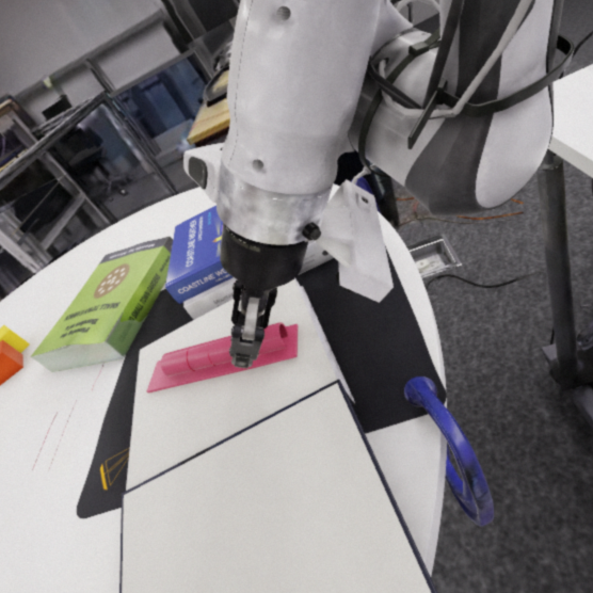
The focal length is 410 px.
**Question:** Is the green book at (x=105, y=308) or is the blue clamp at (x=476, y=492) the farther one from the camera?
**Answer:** the green book

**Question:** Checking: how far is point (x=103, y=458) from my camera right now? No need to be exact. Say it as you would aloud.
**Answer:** twenty-one inches

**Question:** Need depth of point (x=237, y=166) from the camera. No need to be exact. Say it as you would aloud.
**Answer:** eleven inches

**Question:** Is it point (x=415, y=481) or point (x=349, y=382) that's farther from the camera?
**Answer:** point (x=349, y=382)

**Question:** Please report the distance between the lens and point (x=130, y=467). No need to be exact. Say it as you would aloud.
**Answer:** seventeen inches

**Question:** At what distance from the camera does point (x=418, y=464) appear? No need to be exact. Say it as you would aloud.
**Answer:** fourteen inches

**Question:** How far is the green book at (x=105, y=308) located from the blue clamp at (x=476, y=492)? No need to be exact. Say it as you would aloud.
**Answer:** twenty-three inches

